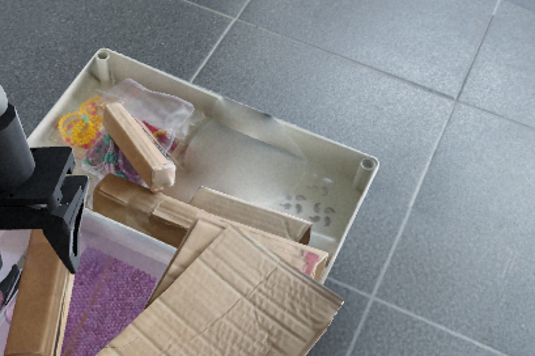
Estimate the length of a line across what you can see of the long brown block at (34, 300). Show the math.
True span ≈ 4.6 cm
Edges: (15, 297), (67, 307)
Apparent span = √((67 - 15)² + (307 - 297)²) = 53 px
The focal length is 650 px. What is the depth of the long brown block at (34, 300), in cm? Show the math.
Distance = focal length × true span / apparent span = 650 × 4.6 / 53 = 56.4 cm
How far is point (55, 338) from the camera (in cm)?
57.0
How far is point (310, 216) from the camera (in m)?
0.708
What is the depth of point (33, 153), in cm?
50.4
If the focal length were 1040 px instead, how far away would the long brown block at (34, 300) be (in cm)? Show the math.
Distance = focal length × true span / apparent span = 1040 × 4.6 / 53 = 90.3 cm
